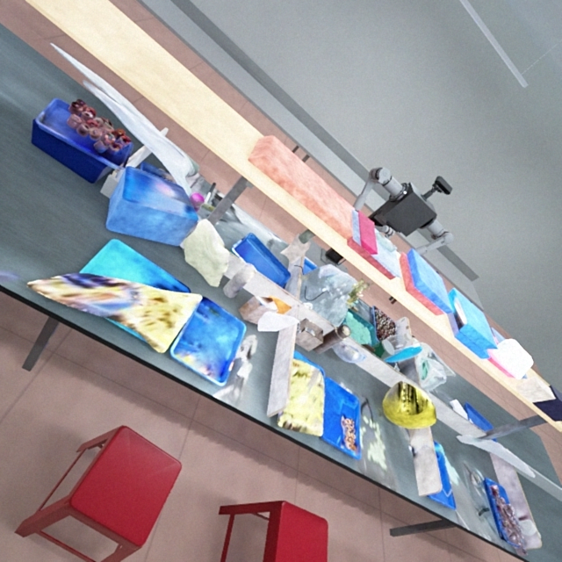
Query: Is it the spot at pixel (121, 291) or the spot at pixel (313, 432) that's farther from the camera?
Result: the spot at pixel (313, 432)
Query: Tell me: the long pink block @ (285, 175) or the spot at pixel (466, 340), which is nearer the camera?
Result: the long pink block @ (285, 175)
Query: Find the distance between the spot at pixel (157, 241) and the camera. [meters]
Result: 1.54m
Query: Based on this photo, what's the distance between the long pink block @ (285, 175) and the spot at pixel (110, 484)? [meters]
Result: 1.21m
